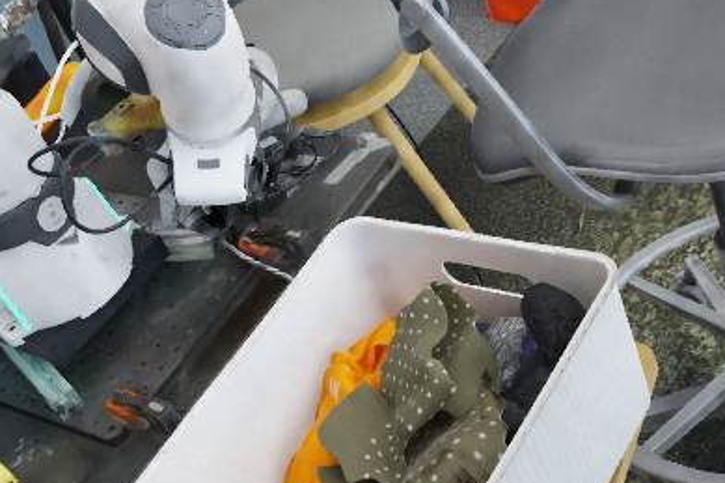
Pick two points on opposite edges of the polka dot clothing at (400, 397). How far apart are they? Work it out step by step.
Physical size ≈ 16.1 cm
Edges: (336, 460), (475, 324)
Size in pixels = √((475 − 336)² + (460 − 324)²) = 194 px
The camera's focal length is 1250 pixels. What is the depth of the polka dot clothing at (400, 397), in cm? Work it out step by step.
Depth = focal length × physical size ÷ size in pixels = 1250 × 16.1 ÷ 194 = 103.7 cm
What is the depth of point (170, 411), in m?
1.134
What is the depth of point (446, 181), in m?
2.599
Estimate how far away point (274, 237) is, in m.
1.274
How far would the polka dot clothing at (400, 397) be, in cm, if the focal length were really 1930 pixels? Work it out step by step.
Depth = focal length × physical size ÷ size in pixels = 1930 × 16.1 ÷ 194 = 160.2 cm
